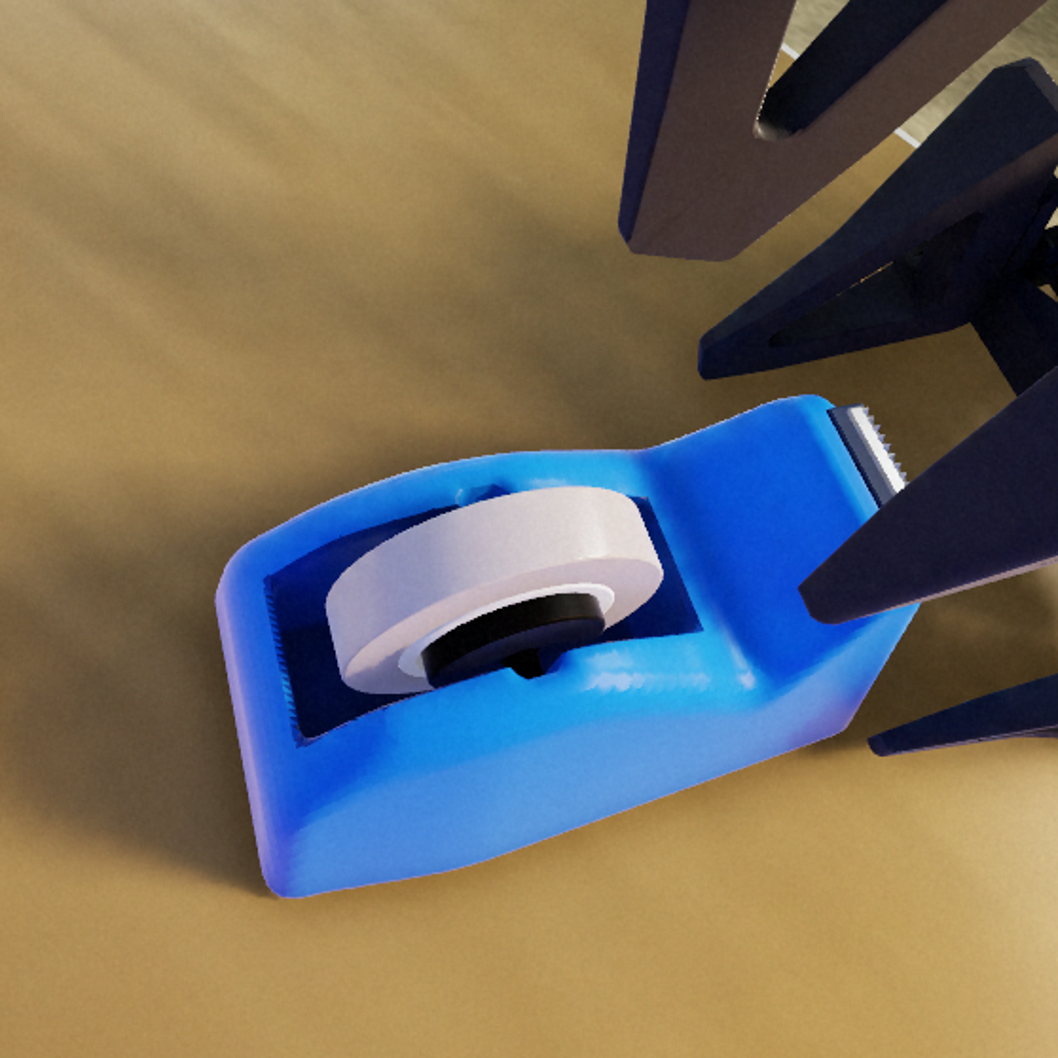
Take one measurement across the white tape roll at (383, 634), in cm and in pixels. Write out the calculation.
Actual span ≈ 4.1 cm
Edge pixels: (332, 639), (645, 529)
Span in pixels = sqrt((645 - 332)^2 + (639 - 529)^2) = 332 px
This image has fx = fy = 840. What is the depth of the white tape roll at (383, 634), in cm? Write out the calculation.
Distance from the camera = focal length * actual span / span in pixels = 840 * 4.1 / 332 = 10.4 cm
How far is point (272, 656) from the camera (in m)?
0.109
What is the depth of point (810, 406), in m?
0.130
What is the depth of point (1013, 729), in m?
0.133
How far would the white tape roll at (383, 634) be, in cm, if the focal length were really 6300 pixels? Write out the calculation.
Distance from the camera = focal length * actual span / span in pixels = 6300 * 4.1 / 332 = 77.8 cm
